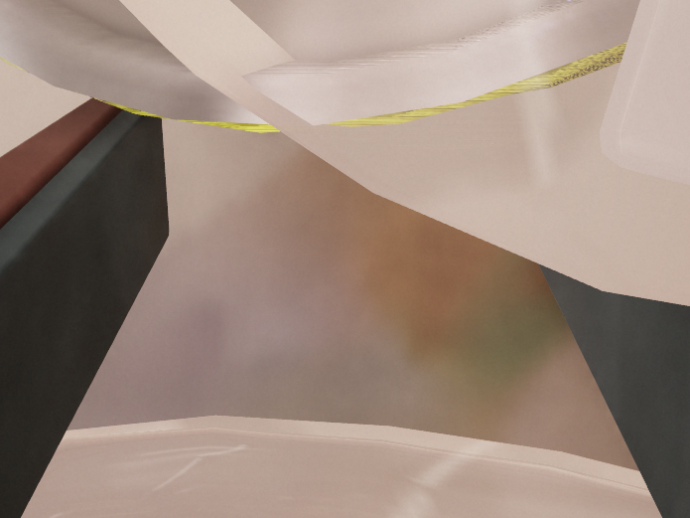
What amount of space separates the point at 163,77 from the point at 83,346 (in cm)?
2.6

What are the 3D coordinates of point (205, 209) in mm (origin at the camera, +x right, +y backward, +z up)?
(-30, -168, 11)

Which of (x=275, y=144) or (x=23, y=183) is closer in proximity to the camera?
(x=23, y=183)

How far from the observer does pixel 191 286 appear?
16.9 centimetres

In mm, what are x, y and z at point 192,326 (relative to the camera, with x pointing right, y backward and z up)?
(-33, -169, -14)

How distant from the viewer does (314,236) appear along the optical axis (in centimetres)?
16.0

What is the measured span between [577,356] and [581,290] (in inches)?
2.46

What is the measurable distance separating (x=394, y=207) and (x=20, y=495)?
0.343 feet

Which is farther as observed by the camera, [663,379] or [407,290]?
[407,290]

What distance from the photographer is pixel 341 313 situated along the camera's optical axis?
15.8 centimetres

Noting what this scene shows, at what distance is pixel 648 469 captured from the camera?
6.6 centimetres

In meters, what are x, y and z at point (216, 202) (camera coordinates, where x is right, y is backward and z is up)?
(-0.027, -0.167, 0.012)

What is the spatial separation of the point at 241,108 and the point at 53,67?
0.064ft

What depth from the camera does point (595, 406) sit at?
0.144 metres

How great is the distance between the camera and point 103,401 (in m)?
0.175

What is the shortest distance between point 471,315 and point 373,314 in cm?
1.9

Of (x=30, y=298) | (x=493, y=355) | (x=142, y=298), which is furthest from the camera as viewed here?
(x=142, y=298)

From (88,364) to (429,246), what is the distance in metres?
0.088

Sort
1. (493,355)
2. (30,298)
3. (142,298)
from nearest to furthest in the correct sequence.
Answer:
1. (30,298)
2. (493,355)
3. (142,298)

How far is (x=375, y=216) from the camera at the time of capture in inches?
6.16

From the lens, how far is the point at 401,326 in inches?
6.09

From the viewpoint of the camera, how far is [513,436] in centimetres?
14.8
